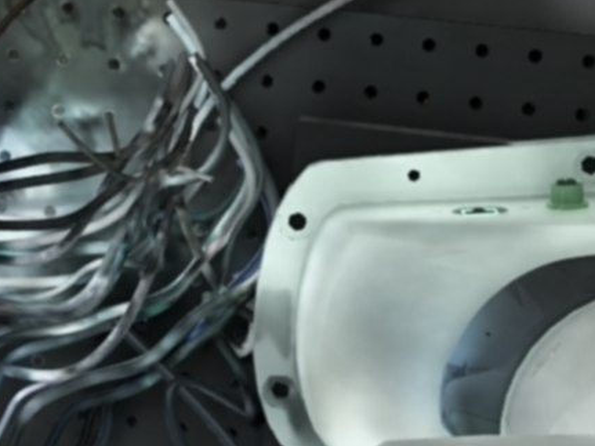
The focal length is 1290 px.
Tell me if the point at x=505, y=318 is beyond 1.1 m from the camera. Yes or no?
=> No
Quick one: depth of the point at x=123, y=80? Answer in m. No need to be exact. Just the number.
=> 0.63
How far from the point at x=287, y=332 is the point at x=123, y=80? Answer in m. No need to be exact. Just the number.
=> 0.15
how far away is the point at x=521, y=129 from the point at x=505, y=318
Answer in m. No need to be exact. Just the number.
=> 0.17
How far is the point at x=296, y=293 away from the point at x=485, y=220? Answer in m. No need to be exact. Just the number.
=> 0.10
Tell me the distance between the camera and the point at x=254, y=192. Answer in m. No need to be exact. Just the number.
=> 0.61
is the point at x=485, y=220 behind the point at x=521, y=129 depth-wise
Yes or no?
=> No
